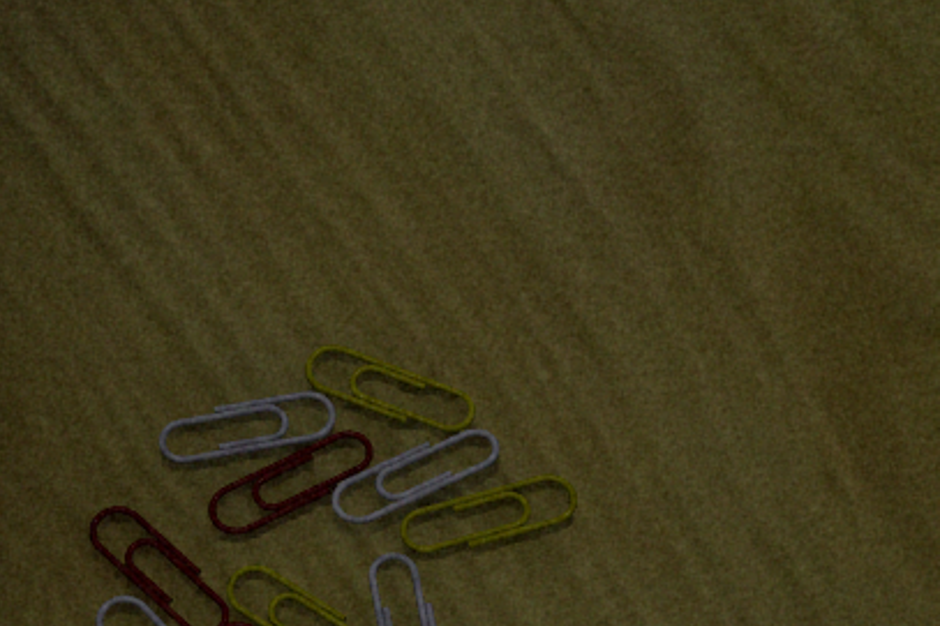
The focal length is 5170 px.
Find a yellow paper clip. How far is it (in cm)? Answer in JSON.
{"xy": [398, 416], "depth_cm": 81.8}
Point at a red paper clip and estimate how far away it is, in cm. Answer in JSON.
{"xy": [289, 504], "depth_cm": 81.1}
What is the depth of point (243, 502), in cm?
81.4
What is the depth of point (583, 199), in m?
0.839
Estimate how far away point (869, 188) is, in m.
0.838
